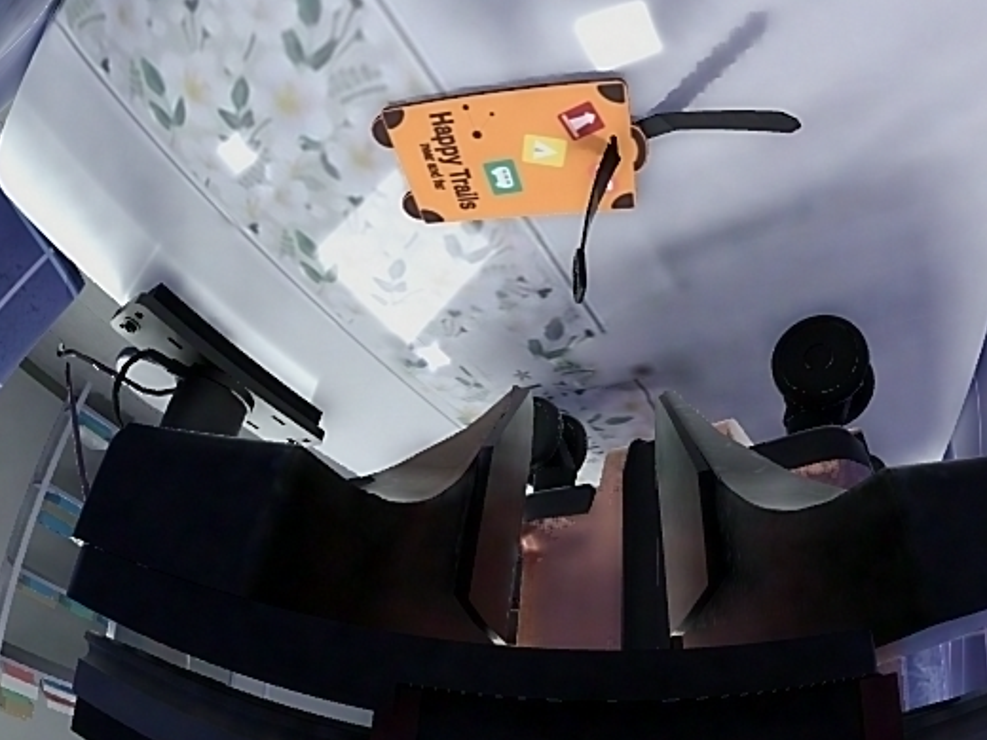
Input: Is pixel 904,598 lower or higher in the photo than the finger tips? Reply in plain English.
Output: In the photo, pixel 904,598 appears lower than the finger tips.
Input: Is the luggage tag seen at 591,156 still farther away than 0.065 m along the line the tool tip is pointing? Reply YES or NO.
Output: YES
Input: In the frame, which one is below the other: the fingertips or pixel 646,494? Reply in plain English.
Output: In the frame, pixel 646,494 is below the fingertips.
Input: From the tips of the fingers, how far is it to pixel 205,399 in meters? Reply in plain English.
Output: My estimate: 0.328 m.
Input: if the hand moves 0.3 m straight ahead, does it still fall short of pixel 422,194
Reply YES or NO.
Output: NO
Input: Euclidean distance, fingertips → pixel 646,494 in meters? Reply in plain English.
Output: About 0.160 m from pixel 646,494.
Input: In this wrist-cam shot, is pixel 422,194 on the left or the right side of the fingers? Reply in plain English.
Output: Left, judging by the image.
